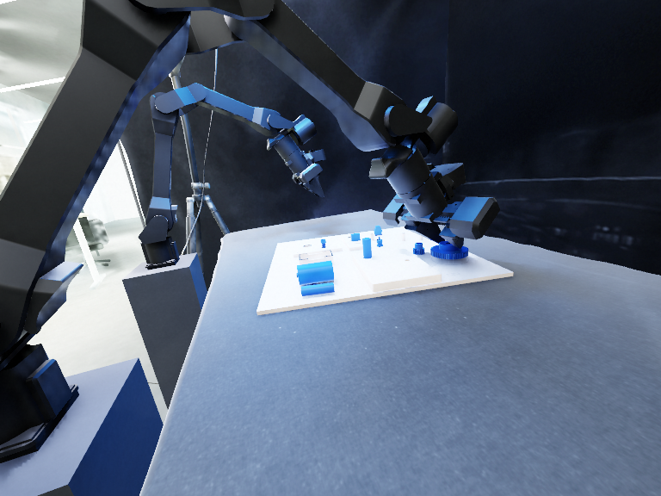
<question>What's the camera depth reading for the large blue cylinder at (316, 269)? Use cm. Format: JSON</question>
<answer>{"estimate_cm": 42.0}</answer>
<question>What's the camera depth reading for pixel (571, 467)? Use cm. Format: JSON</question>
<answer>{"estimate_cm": 15.3}</answer>
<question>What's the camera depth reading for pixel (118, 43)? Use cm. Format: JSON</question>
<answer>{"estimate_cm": 18.8}</answer>
